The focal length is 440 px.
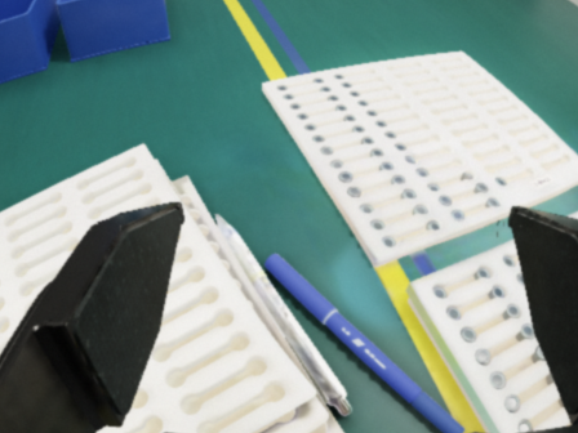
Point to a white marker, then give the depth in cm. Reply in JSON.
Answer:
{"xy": [299, 338], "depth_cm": 23.1}

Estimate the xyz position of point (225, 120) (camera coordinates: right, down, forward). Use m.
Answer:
(-0.055, -0.082, 0.369)

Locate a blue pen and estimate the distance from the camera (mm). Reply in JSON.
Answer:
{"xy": [409, 394], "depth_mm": 212}

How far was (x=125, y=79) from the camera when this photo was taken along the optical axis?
1.365 feet

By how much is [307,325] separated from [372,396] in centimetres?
5.5

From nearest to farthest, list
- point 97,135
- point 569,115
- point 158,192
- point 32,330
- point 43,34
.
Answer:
point 32,330 < point 158,192 < point 97,135 < point 569,115 < point 43,34

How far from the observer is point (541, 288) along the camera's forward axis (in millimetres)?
83

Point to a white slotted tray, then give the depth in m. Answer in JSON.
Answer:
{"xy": [485, 130], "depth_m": 0.360}

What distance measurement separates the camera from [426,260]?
0.913ft

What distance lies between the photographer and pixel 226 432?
0.597 feet

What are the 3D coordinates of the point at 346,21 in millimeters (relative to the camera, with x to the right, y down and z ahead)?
(69, -241, 505)

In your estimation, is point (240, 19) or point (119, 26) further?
point (240, 19)

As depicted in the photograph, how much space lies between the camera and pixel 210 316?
0.720 feet

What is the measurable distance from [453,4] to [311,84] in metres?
0.342

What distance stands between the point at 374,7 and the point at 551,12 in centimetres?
34.6

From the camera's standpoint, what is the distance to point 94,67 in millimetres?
434

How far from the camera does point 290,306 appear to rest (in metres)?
0.257

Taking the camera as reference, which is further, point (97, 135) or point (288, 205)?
point (97, 135)

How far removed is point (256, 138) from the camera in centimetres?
35.4

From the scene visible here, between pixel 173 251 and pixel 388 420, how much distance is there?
169mm
